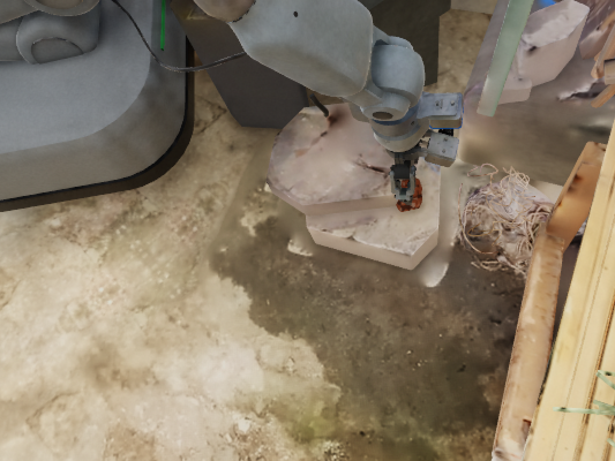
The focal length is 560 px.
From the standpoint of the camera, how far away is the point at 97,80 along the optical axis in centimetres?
105.6

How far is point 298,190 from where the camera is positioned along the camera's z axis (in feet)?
3.36

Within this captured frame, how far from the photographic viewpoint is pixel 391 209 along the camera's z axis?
1.03 meters

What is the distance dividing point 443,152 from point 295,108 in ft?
1.37

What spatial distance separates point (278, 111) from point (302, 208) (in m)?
0.27

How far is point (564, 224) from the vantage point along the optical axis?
0.90 meters

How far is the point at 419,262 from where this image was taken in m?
1.07

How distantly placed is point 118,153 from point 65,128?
106 millimetres

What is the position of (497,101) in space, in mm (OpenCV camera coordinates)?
(298, -201, 883)

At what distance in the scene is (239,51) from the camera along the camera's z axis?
101.5 cm

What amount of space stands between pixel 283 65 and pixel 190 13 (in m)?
0.45

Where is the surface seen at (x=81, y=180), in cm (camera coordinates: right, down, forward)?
(-47.4, -10.5, 115.6)

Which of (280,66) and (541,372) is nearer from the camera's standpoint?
(280,66)

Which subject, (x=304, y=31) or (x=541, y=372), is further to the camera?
(x=541, y=372)

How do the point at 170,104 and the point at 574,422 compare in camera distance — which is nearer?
the point at 574,422

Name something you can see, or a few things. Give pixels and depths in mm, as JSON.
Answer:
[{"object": "green wooden beam", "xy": [517, 10], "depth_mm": 720}, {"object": "pale concrete slab", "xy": [384, 229], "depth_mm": 1022}]

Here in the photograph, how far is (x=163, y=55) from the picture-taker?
3.672ft

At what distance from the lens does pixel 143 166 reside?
3.785 feet
